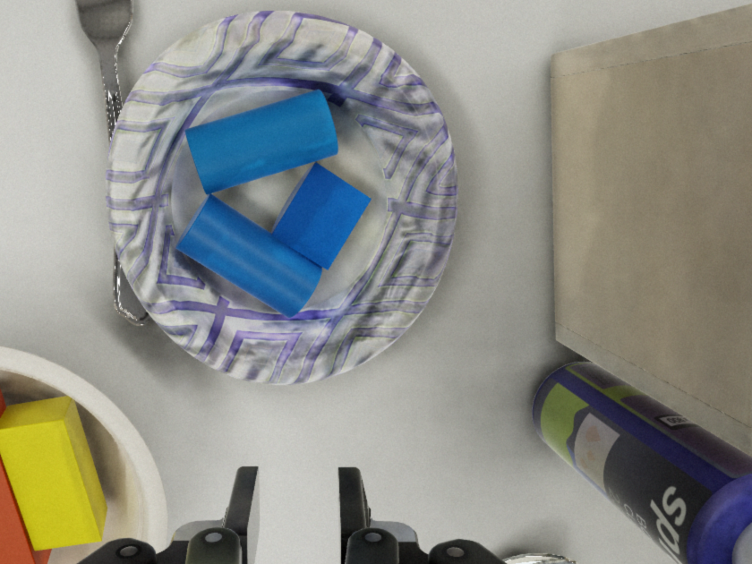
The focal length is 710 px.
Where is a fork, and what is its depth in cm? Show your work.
Location: (114, 14)
Edge pixels: (76, 8), (133, 1)
Span in the image = √((133 - 76)² + (8 - 1)²) = 57 px
Actual span ≈ 2.3 cm
Distance from the camera = focal length · actual span / span in the image = 710 · 2.3 / 57 = 28.6 cm
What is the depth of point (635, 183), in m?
0.277
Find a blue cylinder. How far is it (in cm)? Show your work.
Location: (266, 133)
Edge pixels: (194, 162), (332, 119)
Span in the image = √((332 - 194)² + (162 - 119)²) = 145 px
Actual span ≈ 5.9 cm
Distance from the camera = focal length · actual span / span in the image = 710 · 5.9 / 145 = 28.9 cm
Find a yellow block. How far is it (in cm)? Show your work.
Location: (66, 510)
Edge pixels: (29, 402), (73, 545)
Span in the image = √((73 - 29)² + (545 - 402)²) = 150 px
Actual span ≈ 6.7 cm
Distance from the camera = focal length · actual span / span in the image = 710 · 6.7 / 150 = 31.7 cm
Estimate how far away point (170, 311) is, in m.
0.297
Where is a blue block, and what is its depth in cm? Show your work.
Location: (321, 238)
Edge pixels: (297, 251), (341, 179)
Span in the image = √((341 - 297)² + (251 - 179)²) = 84 px
Actual span ≈ 3.7 cm
Distance from the camera = focal length · actual span / span in the image = 710 · 3.7 / 84 = 31.3 cm
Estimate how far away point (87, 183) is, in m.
0.318
